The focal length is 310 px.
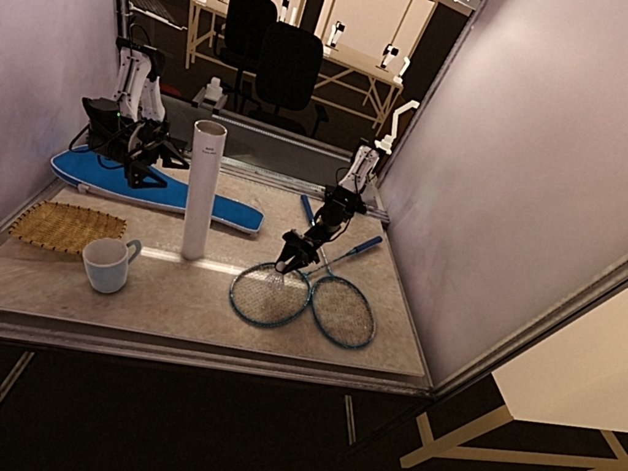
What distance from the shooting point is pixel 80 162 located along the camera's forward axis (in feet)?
3.17

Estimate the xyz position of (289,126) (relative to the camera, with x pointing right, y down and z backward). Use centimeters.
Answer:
(-19.7, -88.3, -249.2)

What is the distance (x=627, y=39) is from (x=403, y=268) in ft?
2.76

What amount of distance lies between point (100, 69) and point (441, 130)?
1278mm

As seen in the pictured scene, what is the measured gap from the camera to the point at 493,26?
1.05m

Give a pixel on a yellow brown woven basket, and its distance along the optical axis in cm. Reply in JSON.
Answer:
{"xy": [79, 220], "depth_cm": 82.2}

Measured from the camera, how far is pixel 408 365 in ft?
2.84

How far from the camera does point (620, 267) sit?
523 mm

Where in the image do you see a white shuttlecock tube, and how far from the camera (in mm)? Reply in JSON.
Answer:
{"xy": [202, 187], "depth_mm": 715}

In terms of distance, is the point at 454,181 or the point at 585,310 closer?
the point at 585,310

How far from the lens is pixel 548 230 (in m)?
0.69

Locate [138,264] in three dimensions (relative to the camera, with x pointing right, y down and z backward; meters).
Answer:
(-0.459, 0.075, -0.803)

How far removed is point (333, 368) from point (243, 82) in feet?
6.92

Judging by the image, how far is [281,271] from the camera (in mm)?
802

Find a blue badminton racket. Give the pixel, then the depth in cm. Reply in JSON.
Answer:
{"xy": [377, 240], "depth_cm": 119.9}

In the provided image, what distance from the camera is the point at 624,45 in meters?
0.63

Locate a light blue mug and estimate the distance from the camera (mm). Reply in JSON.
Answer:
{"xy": [97, 258], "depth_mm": 711}

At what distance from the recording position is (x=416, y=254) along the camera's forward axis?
115.2 centimetres

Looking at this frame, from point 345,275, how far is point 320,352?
0.32 metres

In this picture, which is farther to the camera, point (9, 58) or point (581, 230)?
point (9, 58)
